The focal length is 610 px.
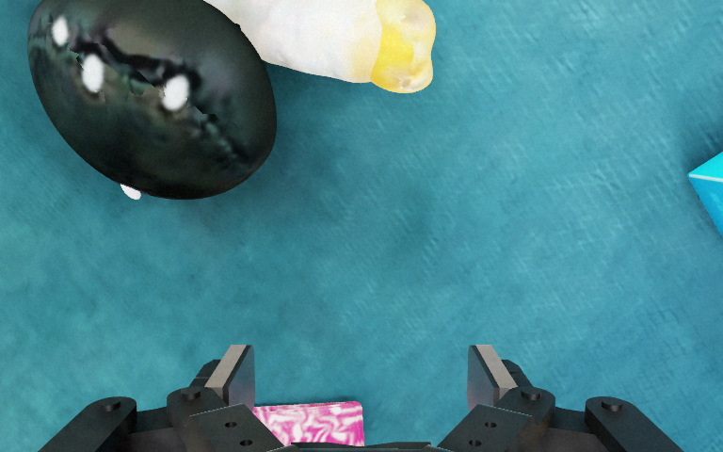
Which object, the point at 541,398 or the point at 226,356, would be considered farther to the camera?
the point at 226,356

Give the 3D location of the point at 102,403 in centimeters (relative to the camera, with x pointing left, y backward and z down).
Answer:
(6.2, -14.7, 4.3)

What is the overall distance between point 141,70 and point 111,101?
0.044ft

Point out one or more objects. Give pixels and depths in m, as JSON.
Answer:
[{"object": "playing card", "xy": [361, 430], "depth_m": 0.275}]

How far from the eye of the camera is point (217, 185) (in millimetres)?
212

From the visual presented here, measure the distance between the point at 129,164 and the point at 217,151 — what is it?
29 millimetres

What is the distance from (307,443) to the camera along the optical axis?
0.441 ft

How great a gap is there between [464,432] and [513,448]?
10 mm

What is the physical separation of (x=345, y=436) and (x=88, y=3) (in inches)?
7.84

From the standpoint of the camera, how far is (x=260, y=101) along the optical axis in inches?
8.07

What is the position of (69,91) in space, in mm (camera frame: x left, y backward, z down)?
(89, -184, -41)

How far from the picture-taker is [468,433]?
0.409 feet

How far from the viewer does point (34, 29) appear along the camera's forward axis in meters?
0.190

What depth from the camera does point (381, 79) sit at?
20.2cm

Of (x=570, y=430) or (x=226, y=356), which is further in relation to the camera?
(x=226, y=356)

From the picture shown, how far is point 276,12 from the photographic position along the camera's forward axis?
0.203 m

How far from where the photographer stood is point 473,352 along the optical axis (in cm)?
19.1
